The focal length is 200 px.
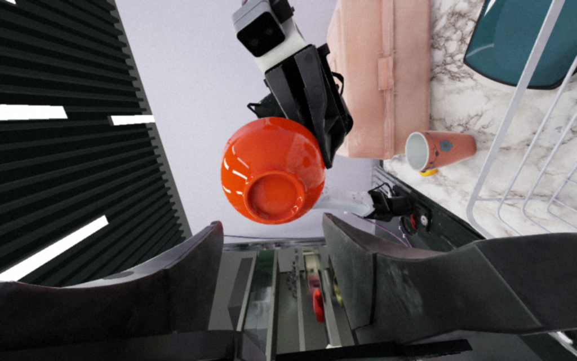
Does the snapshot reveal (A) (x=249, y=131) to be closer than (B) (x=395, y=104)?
Yes

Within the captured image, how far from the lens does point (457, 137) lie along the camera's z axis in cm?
39.9

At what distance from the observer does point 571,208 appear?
25.4cm

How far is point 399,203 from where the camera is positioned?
63.0 centimetres

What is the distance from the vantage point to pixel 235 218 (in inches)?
40.50

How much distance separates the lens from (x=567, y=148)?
0.272m

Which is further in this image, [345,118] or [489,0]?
[489,0]

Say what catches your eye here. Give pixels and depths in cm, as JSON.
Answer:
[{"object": "orange red bowl", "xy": [257, 179], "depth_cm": 16.2}, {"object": "white wire dish rack", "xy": [497, 141], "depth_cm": 24.9}]

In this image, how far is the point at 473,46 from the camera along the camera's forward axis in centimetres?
35.1

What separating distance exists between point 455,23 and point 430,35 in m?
0.070

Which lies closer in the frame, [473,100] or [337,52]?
[473,100]

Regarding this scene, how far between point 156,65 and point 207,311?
0.969 meters

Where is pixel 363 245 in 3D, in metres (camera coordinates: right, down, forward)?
(0.031, 0.027, 0.086)

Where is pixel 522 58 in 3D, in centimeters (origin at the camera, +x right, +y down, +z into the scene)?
(32.8, -17.0, 28.7)

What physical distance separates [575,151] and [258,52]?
420mm

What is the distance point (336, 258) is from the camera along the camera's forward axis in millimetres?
123

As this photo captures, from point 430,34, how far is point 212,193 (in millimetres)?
952

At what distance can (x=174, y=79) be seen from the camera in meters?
0.804
